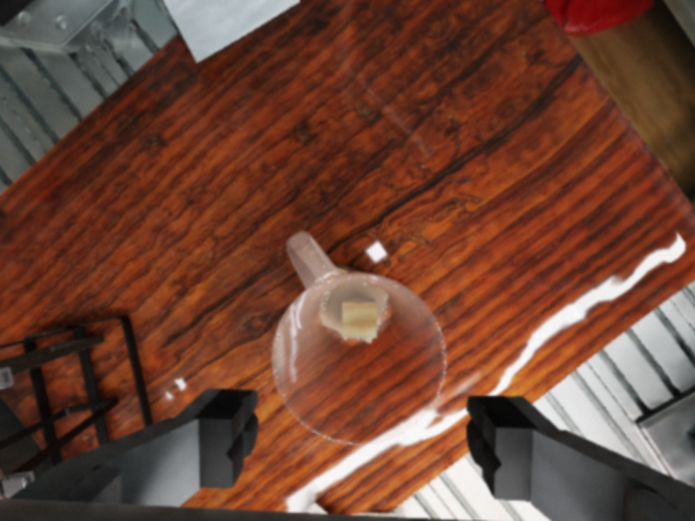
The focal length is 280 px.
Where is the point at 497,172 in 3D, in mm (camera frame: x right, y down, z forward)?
(175, -103, 322)

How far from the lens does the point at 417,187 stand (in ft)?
1.06

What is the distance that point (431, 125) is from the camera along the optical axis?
1.054 ft

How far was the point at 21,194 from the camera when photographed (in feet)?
1.10

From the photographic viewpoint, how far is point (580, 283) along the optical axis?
1.067ft

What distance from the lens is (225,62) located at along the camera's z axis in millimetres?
324

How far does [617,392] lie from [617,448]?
0.07 meters

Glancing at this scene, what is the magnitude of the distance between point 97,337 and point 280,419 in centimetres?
23.1

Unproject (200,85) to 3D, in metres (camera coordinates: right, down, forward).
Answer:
(-0.174, -0.206, 0.325)

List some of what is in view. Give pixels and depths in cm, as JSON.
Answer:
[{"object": "clear glass cup", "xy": [310, 340], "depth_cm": 20.2}, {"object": "black cup rack", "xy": [30, 353], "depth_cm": 31.0}, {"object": "small wooden block", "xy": [354, 318], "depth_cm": 23.7}]

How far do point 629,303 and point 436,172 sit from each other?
0.27m

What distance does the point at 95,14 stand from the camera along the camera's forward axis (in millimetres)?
309

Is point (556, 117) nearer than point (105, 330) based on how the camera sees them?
Yes

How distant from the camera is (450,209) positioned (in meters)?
0.32

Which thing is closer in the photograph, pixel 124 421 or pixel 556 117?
pixel 556 117

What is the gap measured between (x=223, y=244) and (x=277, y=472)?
0.29 m

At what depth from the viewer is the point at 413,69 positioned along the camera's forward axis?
319mm
